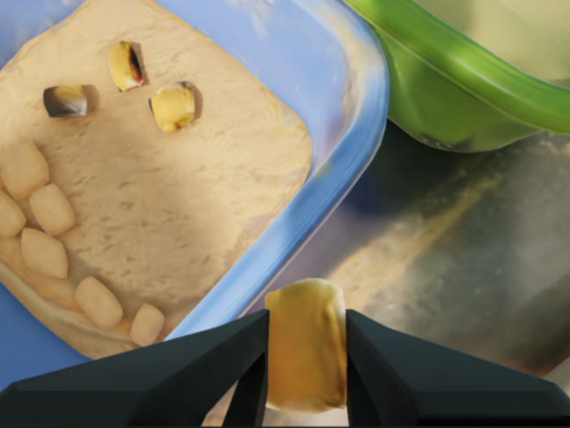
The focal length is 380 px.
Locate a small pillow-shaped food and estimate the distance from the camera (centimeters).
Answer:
(65, 96), 27.6 centimeters

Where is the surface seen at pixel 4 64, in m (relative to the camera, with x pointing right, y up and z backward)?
(-0.196, 0.105, -0.291)

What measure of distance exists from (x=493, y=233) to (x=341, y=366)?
21.5 centimetres

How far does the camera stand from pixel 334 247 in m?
0.274

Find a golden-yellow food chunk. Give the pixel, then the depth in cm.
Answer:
(296, 354), 10.4 cm

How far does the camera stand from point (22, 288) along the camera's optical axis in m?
0.262

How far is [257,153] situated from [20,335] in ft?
0.590

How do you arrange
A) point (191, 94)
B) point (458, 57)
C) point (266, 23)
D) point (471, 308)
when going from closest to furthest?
1. point (458, 57)
2. point (266, 23)
3. point (471, 308)
4. point (191, 94)

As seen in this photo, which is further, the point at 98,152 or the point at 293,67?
the point at 98,152

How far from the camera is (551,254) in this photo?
254mm

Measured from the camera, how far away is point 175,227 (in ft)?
0.895

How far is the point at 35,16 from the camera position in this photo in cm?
28.5

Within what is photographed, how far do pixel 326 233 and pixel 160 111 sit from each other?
0.467ft

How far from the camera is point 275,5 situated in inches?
8.45

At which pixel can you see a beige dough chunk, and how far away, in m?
(93, 305), 0.249 m

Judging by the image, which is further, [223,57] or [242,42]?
[223,57]

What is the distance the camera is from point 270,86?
0.913ft

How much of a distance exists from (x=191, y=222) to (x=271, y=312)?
0.173m

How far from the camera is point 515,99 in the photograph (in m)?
0.142

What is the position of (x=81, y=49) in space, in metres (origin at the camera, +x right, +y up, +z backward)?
(-0.146, 0.120, -0.292)
